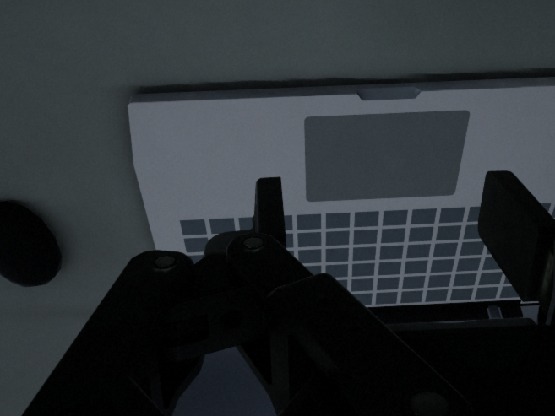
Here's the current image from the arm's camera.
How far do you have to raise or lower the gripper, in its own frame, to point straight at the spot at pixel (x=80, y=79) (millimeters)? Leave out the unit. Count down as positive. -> +26
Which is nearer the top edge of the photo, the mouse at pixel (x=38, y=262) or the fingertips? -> the fingertips
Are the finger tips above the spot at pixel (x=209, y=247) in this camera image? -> yes
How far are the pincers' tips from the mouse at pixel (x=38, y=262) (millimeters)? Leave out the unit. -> 404
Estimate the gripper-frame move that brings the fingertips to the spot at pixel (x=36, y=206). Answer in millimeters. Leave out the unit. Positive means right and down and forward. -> [-230, +139, +289]
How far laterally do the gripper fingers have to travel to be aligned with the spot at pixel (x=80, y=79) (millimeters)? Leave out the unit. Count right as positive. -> -167
